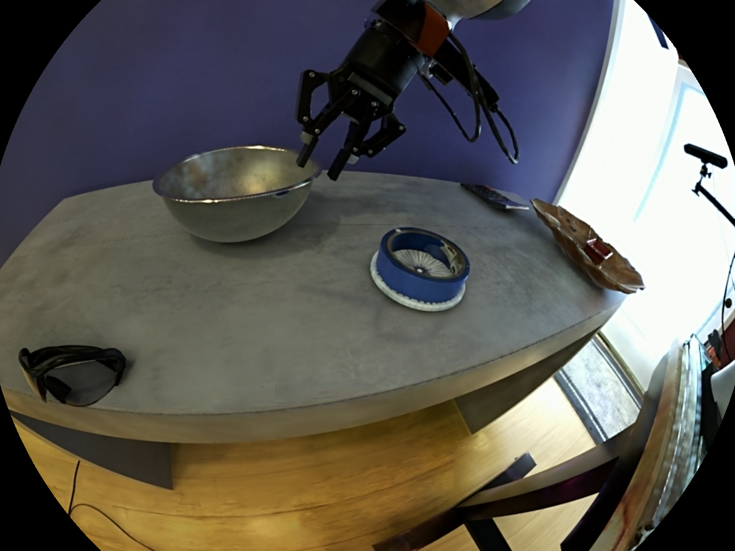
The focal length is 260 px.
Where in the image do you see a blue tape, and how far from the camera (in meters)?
(420,291), 0.231 meters

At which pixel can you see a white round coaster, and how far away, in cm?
[388,292], 24.3 cm

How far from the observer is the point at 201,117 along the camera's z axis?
1.160 feet

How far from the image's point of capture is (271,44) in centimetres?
31.1

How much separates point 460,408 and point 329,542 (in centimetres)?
69.1

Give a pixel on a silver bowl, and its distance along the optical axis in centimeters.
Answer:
(252, 175), 34.0 centimeters

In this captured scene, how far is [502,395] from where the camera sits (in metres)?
0.71

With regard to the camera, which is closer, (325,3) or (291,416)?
(291,416)

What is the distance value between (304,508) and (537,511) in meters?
0.86

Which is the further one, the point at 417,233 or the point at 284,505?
the point at 284,505

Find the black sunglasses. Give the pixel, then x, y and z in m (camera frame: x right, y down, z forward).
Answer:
(103,379), at (-0.184, 0.073, 0.107)

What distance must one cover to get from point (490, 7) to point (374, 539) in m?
1.10

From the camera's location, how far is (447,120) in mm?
516

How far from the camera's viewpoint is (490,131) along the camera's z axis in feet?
1.84

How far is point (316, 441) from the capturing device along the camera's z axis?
29.63 inches

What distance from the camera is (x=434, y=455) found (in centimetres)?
76.4

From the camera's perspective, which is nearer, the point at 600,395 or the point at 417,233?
the point at 417,233

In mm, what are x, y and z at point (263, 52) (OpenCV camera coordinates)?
(-180, -386, 317)

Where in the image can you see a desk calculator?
(489, 193)

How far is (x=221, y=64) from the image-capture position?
0.30m

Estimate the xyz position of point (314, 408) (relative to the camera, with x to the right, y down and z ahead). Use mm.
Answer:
(-36, 90, 161)
